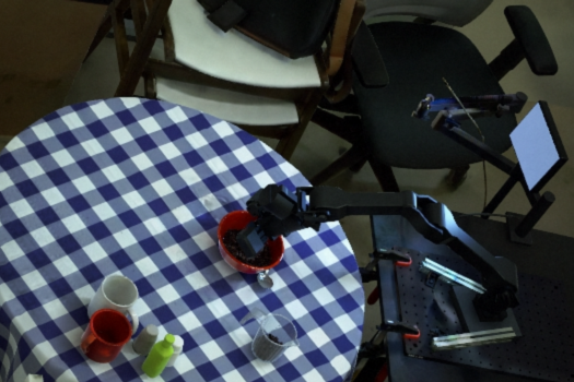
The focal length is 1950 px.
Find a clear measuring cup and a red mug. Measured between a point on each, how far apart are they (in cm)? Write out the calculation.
Clear measuring cup: pixel (271, 350), depth ≈ 423.3 cm
Red mug: pixel (109, 343), depth ≈ 405.1 cm
Offset across the image ≈ 34.1 cm
Depth offset = 423.3 - 405.1 = 18.2 cm
Total distance = √(offset across the image² + depth offset²) = √(34.1² + 18.2²) = 38.7 cm
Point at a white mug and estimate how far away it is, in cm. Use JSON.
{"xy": [126, 291], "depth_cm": 417.6}
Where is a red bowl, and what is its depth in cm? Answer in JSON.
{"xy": [232, 221], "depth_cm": 444.6}
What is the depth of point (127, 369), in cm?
412.8
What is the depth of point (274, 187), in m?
4.248
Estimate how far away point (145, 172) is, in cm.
448.6
